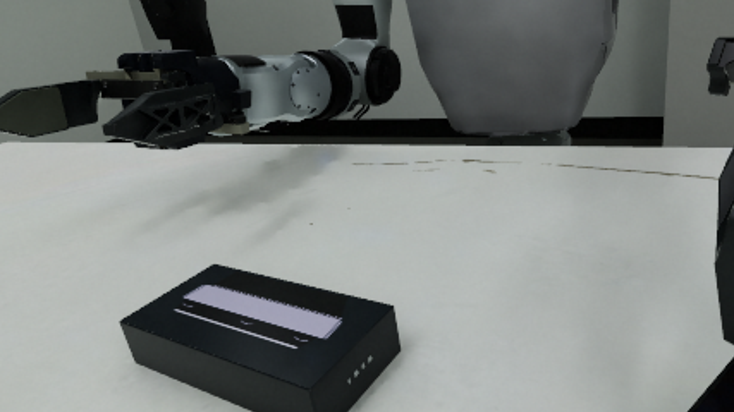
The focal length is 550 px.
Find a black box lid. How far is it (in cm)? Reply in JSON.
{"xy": [236, 357], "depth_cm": 20.4}
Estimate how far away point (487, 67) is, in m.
0.518
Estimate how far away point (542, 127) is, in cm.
53.2
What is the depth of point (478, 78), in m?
0.528
